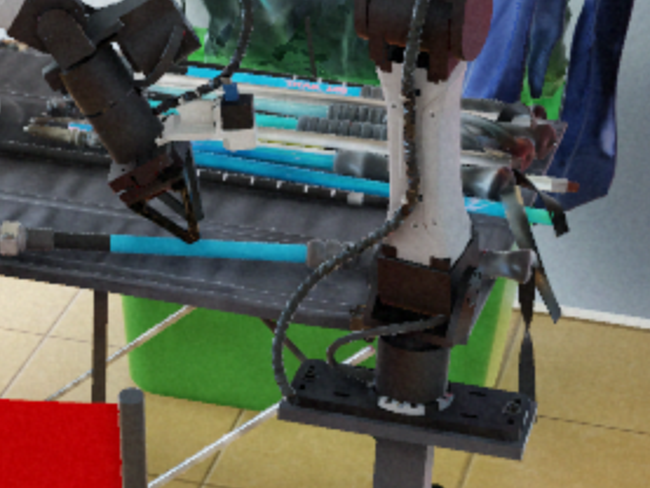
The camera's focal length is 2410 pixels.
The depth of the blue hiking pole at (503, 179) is 244 centimeters.
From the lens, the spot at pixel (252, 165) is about 247 centimeters away.
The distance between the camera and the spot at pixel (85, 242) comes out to 228 centimeters.
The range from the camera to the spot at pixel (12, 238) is 227 centimeters.
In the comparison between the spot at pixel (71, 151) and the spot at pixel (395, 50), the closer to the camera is the spot at pixel (395, 50).
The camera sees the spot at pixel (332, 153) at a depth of 251 centimeters.
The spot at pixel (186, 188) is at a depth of 222 centimeters.
